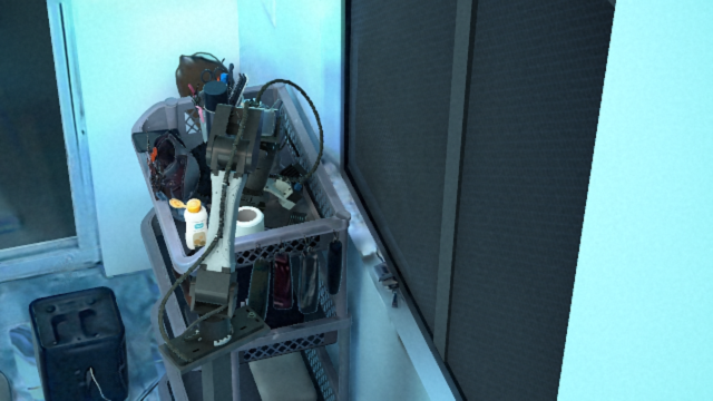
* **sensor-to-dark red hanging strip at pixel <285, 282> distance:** 305 cm
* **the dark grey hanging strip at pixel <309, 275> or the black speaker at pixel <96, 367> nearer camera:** the dark grey hanging strip
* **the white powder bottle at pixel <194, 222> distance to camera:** 308 cm
